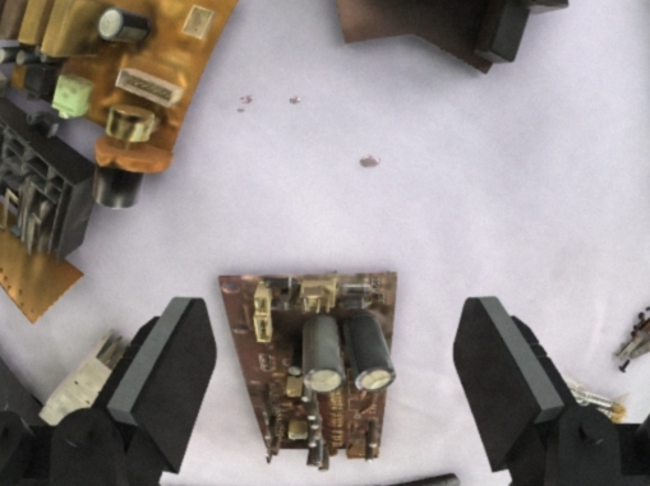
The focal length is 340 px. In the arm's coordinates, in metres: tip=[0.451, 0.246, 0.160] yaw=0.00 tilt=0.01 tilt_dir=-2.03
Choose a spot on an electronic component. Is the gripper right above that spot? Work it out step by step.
Electronic component: at (32, 282)
Going straight down, the gripper lands at: (334, 229)
Error right in the image: about -0.141 m
Error up in the image: about -0.012 m
Image right, in the arm's axes = (cos(yaw), sin(yaw)) = (cos(0.00), sin(0.00)) = (1.000, 0.000)
Image up, in the arm's axes = (-sin(yaw), cos(yaw)) = (0.000, 1.000)
Move = error right * image right + error up * image up = -0.141 * (1.000, 0.000) + (-0.012) * (0.000, 1.000) = (-0.141, -0.012) m
Goal = tip + move = (0.451, 0.246) + (-0.141, -0.012) = (0.310, 0.234) m
Distance to move = sqrt((-0.141)^2 + (-0.012)^2) = 0.142 m
Lined up (within 0.02 m)? 0.142 >= 0.02, so no
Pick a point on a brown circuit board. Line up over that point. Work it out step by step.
Brown circuit board: at (296, 327)
Going straight down, the gripper lands at: (334, 229)
Error right in the image: about -0.017 m
Error up in the image: about -0.047 m
Image right, in the arm's axes = (cos(yaw), sin(yaw)) = (cos(0.00), sin(0.00)) = (1.000, 0.000)
Image up, in the arm's axes = (-sin(yaw), cos(yaw)) = (0.000, 1.000)
Move = error right * image right + error up * image up = -0.017 * (1.000, 0.000) + (-0.047) * (0.000, 1.000) = (-0.017, -0.047) m
Goal = tip + move = (0.451, 0.246) + (-0.017, -0.047) = (0.434, 0.199) m
Distance to move = sqrt((-0.017)^2 + (-0.047)^2) = 0.050 m
Lined up before the move (within 0.02 m)? 0.050 >= 0.02, so no
